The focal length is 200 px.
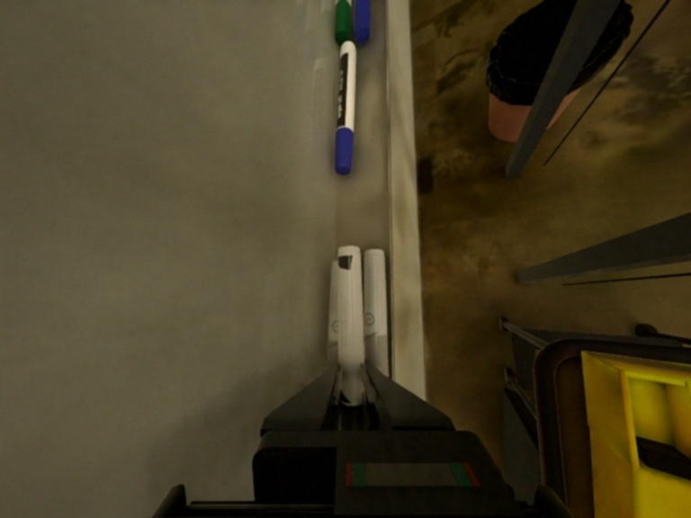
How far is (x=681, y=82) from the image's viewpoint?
65.0 centimetres

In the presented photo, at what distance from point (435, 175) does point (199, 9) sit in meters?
1.02

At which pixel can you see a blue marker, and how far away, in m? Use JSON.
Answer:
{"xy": [348, 115], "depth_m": 0.192}

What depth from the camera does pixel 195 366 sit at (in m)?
0.09

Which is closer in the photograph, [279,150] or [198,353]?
[198,353]

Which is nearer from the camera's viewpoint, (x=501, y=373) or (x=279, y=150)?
(x=279, y=150)

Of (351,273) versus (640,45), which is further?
(640,45)

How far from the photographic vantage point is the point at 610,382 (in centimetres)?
12.6

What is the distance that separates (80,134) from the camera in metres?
0.06

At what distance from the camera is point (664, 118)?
2.147ft

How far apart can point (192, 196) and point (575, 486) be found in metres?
0.32

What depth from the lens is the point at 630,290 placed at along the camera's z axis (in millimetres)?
631

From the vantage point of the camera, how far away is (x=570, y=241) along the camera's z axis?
709 mm

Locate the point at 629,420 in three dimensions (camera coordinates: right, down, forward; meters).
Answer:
(0.160, 0.091, 0.115)

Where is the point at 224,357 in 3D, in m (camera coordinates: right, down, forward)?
(-0.058, 0.047, 0.097)

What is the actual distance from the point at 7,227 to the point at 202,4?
12.4 centimetres

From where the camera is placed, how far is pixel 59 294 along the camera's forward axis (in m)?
0.06

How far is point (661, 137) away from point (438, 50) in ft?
3.11
